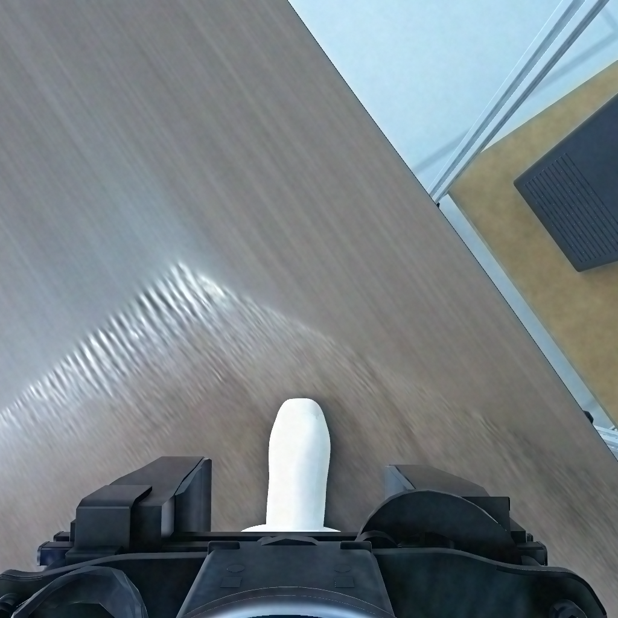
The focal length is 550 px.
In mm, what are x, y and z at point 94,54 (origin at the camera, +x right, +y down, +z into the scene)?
(-90, -107, 231)

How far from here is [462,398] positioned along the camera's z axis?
0.720ft

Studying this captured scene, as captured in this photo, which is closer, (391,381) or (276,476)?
(276,476)

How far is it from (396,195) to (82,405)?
0.153 meters

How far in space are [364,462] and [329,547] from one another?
0.424 feet

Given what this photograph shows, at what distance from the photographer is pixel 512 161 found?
78.5cm

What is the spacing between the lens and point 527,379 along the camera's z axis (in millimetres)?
220

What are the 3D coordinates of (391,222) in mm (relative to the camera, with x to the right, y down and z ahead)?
(34, -36, 225)

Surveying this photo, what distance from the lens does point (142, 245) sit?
22.5 centimetres

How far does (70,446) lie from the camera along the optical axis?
8.63 inches

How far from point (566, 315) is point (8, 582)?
79.3 cm

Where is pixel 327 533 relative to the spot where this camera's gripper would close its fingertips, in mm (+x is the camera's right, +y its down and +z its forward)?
(7, -6, -39)

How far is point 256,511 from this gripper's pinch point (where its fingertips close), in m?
0.069

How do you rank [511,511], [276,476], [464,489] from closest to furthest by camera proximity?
[464,489]
[276,476]
[511,511]

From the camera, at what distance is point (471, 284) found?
22.3 cm

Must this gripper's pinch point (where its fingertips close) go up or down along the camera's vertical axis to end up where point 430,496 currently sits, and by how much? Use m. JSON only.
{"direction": "up", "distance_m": 0.020}

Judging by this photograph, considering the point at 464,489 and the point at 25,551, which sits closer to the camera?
the point at 464,489

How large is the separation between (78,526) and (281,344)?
0.124m

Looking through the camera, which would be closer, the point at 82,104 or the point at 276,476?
the point at 276,476

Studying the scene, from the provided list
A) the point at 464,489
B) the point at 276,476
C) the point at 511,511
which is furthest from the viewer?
the point at 511,511

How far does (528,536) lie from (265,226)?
15.1cm

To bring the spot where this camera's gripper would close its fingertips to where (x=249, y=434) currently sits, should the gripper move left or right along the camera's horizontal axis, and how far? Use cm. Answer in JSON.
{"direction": "left", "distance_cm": 2.1}

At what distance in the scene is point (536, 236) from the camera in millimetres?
777

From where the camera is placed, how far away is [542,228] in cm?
77.8

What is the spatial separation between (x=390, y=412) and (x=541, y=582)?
12.9cm

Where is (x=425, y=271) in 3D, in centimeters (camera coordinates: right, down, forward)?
(4.7, -1.5, 22.3)

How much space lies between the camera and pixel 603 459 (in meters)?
0.217
